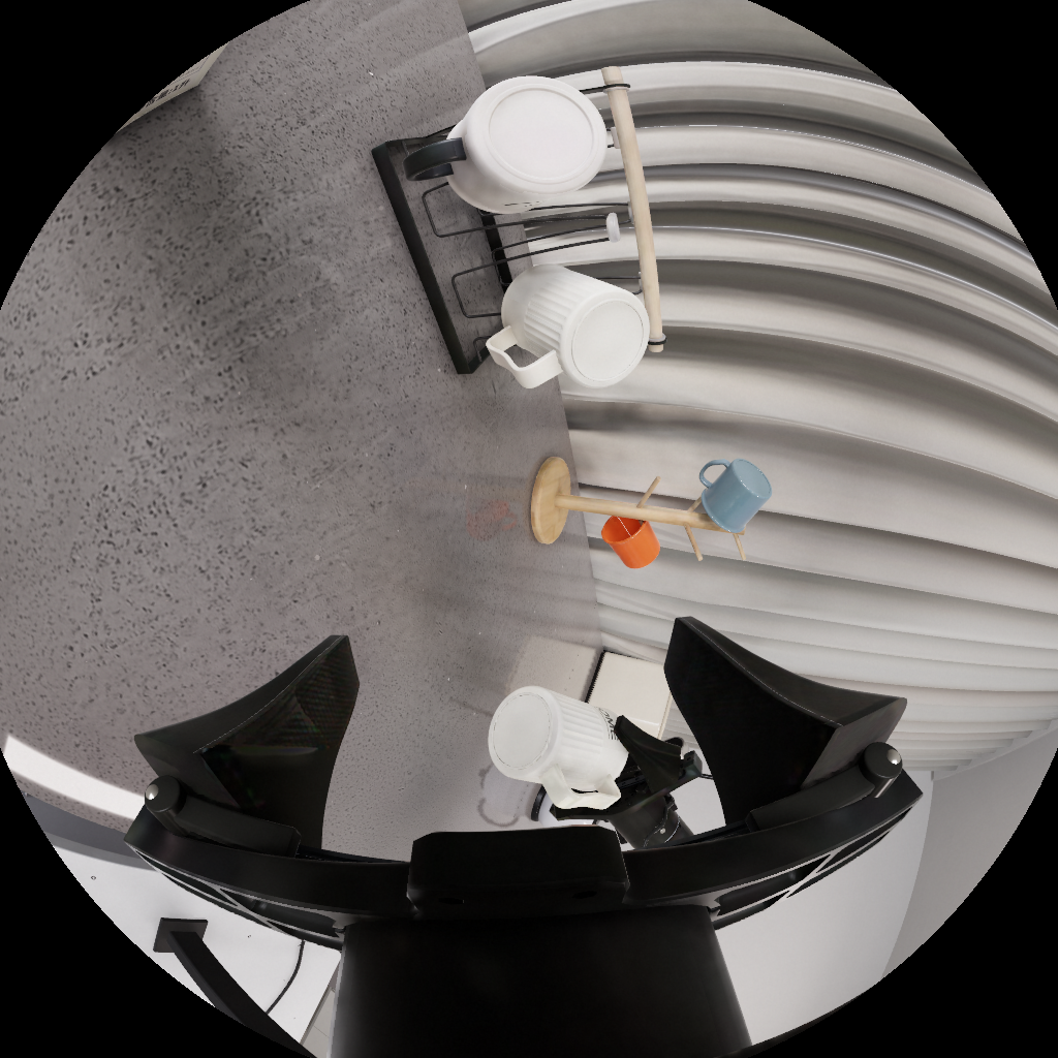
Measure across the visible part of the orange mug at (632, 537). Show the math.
True size ≈ 6.5 cm
Endpoints: (615, 553), (649, 523)
Apparent size = sqrt((649 - 615)^2 + (553 - 523)^2) = 45 px
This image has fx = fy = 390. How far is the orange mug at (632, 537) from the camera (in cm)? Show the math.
Distance from the camera = focal length * true size / apparent size = 390 * 6.5 / 45 = 56.3 cm
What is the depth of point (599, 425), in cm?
63.2
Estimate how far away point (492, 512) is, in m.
0.444
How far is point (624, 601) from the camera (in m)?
0.956
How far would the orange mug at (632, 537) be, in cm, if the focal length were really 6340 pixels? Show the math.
Distance from the camera = focal length * true size / apparent size = 6340 * 6.5 / 45 = 915.8 cm
